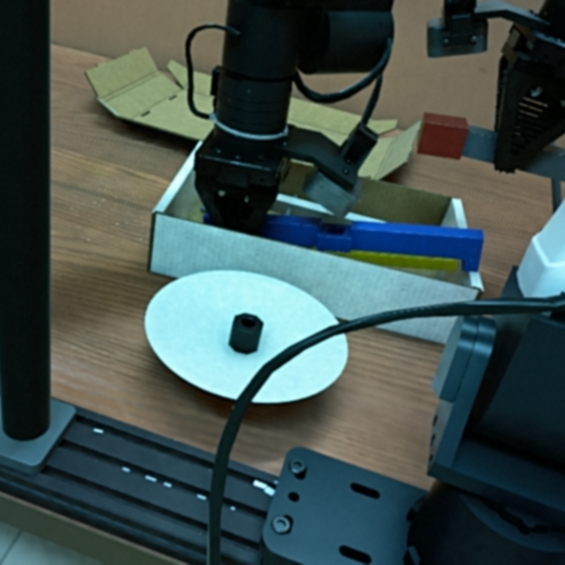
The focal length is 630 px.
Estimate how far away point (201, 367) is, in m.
0.40
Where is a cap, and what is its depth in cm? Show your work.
Position in the image: (434, 137)
Opposite edges: (418, 132), (465, 139)
Size in the image = sqrt((465 - 418)**2 + (139 - 132)**2) = 48 px
Real size ~ 3.6 cm
Distance from the camera = focal length * real size / size in the image = 630 * 3.6 / 48 = 47.2 cm
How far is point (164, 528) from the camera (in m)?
0.33
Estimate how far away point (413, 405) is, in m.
0.46
